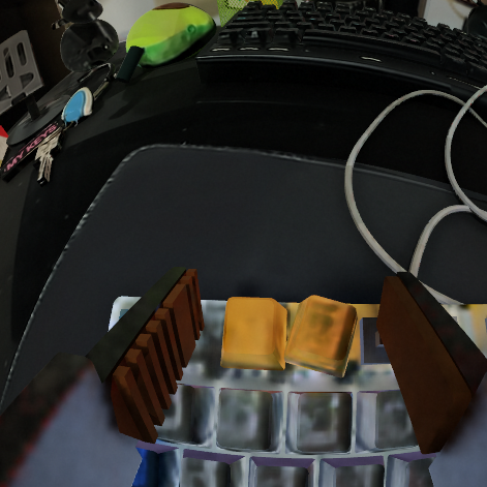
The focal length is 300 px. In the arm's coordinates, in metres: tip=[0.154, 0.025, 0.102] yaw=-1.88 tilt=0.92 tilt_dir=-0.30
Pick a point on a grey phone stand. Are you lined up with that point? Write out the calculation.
Grey phone stand: pixel (16, 82)
Going straight down, the gripper lands at: (290, 323)
Gap right in the image ≈ -0.262 m
Gap up in the image ≈ 0.204 m
Image right, in the arm's axes = (cos(yaw), sin(yaw)) = (cos(-1.88), sin(-1.88)) = (-0.304, -0.953)
Image up, in the arm's axes = (-sin(yaw), cos(yaw)) = (0.953, -0.304)
Move = gap right × image right + gap up × image up = -0.262 × (-0.304, -0.953) + 0.204 × (0.953, -0.304) = (0.274, 0.188) m
Goal = tip + move = (0.154, 0.025) + (0.274, 0.188) = (0.428, 0.213) m
Length of the move = √(0.274² + 0.188²) = 0.332 m
Lined up (within 0.02 m)? 0.332 ≥ 0.02, so no
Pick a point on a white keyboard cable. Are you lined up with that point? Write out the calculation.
White keyboard cable: pixel (420, 249)
Going straight down, the gripper lands at: (290, 323)
Gap right in the image ≈ 0.052 m
Gap up in the image ≈ 0.037 m
Image right, in the arm's axes = (cos(yaw), sin(yaw)) = (cos(-1.88), sin(-1.88)) = (-0.304, -0.953)
Image up, in the arm's axes = (-sin(yaw), cos(yaw)) = (0.953, -0.304)
Move = gap right × image right + gap up × image up = 0.052 × (-0.304, -0.953) + 0.037 × (0.953, -0.304) = (0.019, -0.061) m
Goal = tip + move = (0.154, 0.025) + (0.019, -0.061) = (0.173, -0.036) m
Length of the move = √(0.019² + (-0.061)²) = 0.064 m
Lined up (within 0.02 m)? 0.064 ≥ 0.02, so no
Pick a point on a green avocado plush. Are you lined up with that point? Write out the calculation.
Green avocado plush: pixel (164, 25)
Going straight down, the gripper lands at: (290, 323)
Gap right in the image ≈ -0.126 m
Gap up in the image ≈ 0.282 m
Image right, in the arm's axes = (cos(yaw), sin(yaw)) = (cos(-1.88), sin(-1.88)) = (-0.304, -0.953)
Image up, in the arm's axes = (-sin(yaw), cos(yaw)) = (0.953, -0.304)
Move = gap right × image right + gap up × image up = -0.126 × (-0.304, -0.953) + 0.282 × (0.953, -0.304) = (0.307, 0.034) m
Goal = tip + move = (0.154, 0.025) + (0.307, 0.034) = (0.461, 0.059) m
Length of the move = √(0.307² + 0.034²) = 0.309 m
Lined up (within 0.02 m)? 0.309 ≥ 0.02, so no
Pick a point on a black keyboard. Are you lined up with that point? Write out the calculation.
Black keyboard: pixel (407, 65)
Going straight down, the gripper lands at: (290, 323)
Gap right in the image ≈ 0.088 m
Gap up in the image ≈ 0.201 m
Image right, in the arm's axes = (cos(yaw), sin(yaw)) = (cos(-1.88), sin(-1.88)) = (-0.304, -0.953)
Image up, in the arm's axes = (-sin(yaw), cos(yaw)) = (0.953, -0.304)
Move = gap right × image right + gap up × image up = 0.088 × (-0.304, -0.953) + 0.201 × (0.953, -0.304) = (0.165, -0.145) m
Goal = tip + move = (0.154, 0.025) + (0.165, -0.145) = (0.319, -0.120) m
Length of the move = √(0.165² + (-0.145)²) = 0.220 m
Lined up (within 0.02 m)? 0.220 ≥ 0.02, so no
